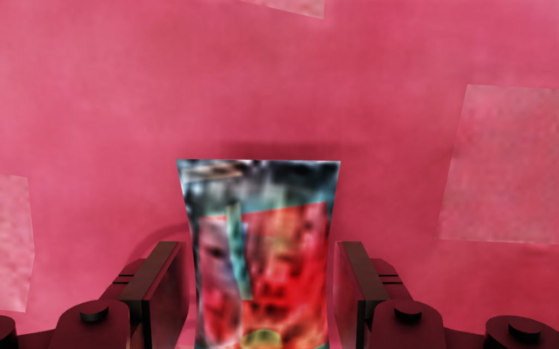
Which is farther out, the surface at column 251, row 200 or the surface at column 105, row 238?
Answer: The surface at column 105, row 238
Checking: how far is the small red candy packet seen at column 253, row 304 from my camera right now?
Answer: 12 centimetres
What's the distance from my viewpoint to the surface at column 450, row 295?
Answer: 16 centimetres
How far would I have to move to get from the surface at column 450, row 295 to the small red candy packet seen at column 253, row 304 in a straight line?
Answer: 8 centimetres
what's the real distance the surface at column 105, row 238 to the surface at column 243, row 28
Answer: 8 centimetres
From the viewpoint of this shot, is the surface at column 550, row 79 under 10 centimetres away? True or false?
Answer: False
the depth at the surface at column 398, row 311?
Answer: 8 centimetres
